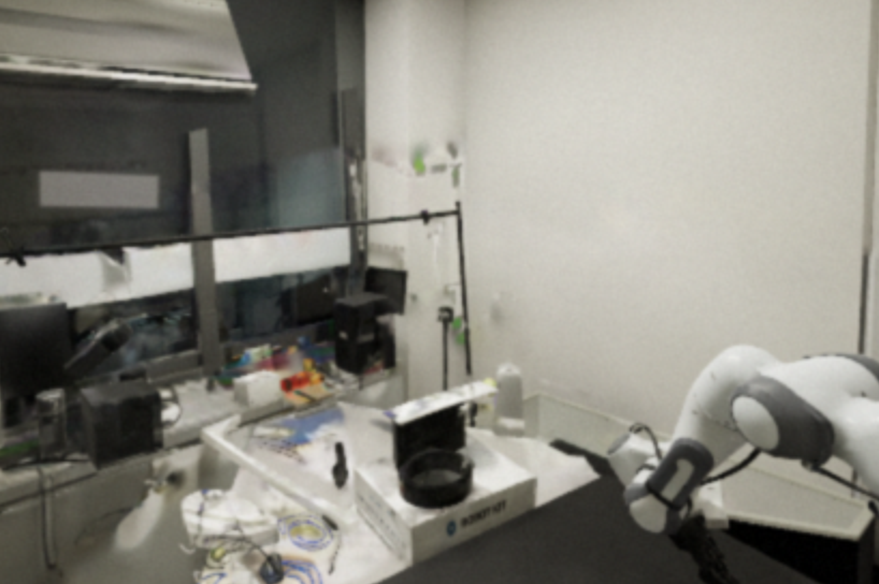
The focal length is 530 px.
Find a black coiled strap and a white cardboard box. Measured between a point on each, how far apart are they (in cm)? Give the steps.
Black coiled strap: at (437, 479), depth ≈ 147.7 cm
White cardboard box: at (510, 494), depth ≈ 146.7 cm
Difference across the image ≈ 20.3 cm
Depth difference = 147.7 - 146.7 = 1.0 cm
Total distance = √(difference across the image² + depth difference²) = √(20.3² + 1.0²) = 20.3 cm
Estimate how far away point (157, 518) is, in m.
1.927
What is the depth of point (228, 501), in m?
1.541
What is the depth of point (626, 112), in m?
2.337
